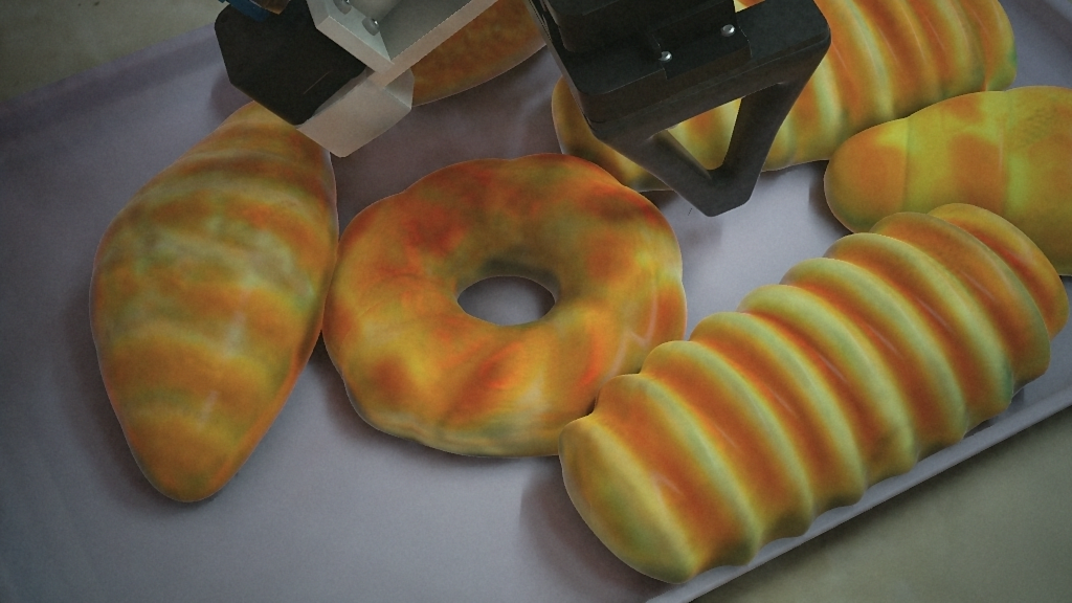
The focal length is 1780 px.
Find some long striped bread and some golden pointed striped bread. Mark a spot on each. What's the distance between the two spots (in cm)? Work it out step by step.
Long striped bread: at (791, 404), depth ≈ 45.3 cm
Golden pointed striped bread: at (218, 345), depth ≈ 48.3 cm
Offset across the image ≈ 15.2 cm
Depth offset = 48.3 − 45.3 = 3.0 cm
Straight-line distance = √(offset across the image² + depth offset²) = √(15.2² + 3.0²) = 15.5 cm
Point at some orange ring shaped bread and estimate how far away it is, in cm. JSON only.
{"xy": [625, 281], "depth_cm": 50.4}
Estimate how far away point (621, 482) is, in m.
0.447
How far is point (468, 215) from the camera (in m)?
0.526
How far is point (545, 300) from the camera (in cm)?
52.9
